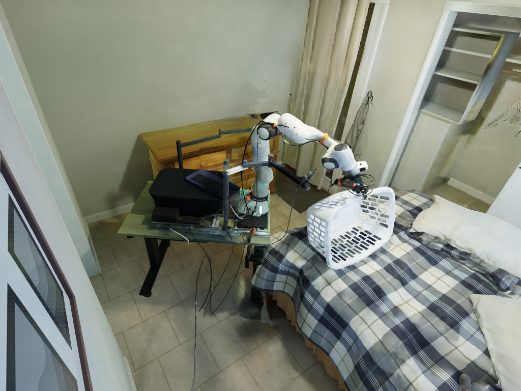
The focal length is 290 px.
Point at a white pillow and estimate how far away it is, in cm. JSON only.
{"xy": [495, 246], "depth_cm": 170.0}
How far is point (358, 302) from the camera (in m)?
1.601
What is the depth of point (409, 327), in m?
1.510
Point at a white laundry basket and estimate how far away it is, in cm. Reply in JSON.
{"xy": [341, 205], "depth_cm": 158.1}
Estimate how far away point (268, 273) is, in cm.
198.3
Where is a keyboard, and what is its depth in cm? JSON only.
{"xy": [209, 179], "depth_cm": 203.5}
